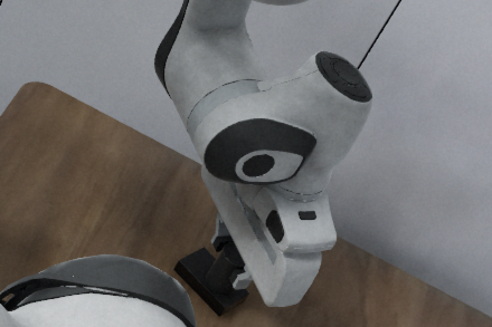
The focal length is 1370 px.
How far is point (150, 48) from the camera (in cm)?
161.0
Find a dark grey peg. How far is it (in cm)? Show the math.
Pixel: (217, 276)
Edges: (200, 248), (232, 309)
Size in the image = sqrt((232 - 200)^2 + (309 - 248)^2) = 69 px
Actual size ≈ 8.1 cm
Distance from the camera = focal length * actual size / size in the image = 1370 * 8.1 / 69 = 160.8 cm
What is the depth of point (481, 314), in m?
1.75
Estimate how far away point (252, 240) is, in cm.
144.9
